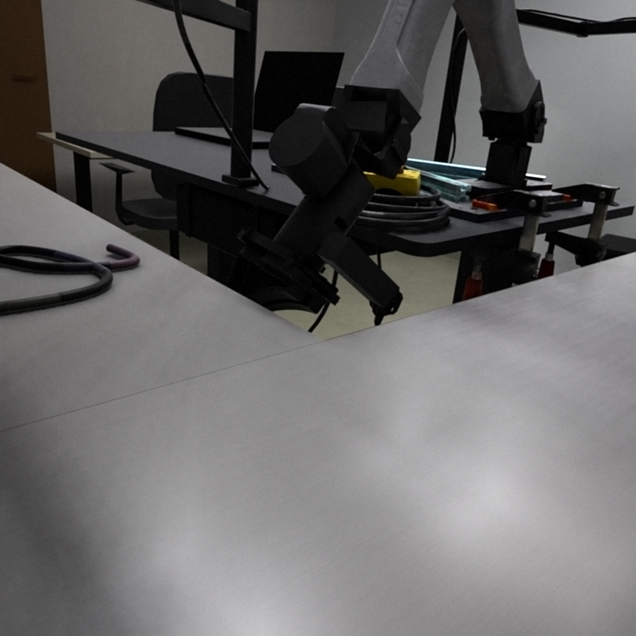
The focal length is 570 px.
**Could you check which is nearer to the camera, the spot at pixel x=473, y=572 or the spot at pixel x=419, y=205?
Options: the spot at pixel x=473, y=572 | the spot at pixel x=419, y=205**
the spot at pixel x=473, y=572

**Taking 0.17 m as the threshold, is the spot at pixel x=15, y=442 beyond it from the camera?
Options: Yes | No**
Yes

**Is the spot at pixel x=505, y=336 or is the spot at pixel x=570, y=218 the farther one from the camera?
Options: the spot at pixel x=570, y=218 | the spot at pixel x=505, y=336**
the spot at pixel x=570, y=218

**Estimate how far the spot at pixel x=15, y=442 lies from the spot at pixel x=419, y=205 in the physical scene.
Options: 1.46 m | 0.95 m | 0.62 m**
0.62 m

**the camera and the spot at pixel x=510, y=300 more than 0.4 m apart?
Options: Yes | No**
Yes

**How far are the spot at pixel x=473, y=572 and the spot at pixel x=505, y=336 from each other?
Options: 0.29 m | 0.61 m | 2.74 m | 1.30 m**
0.29 m

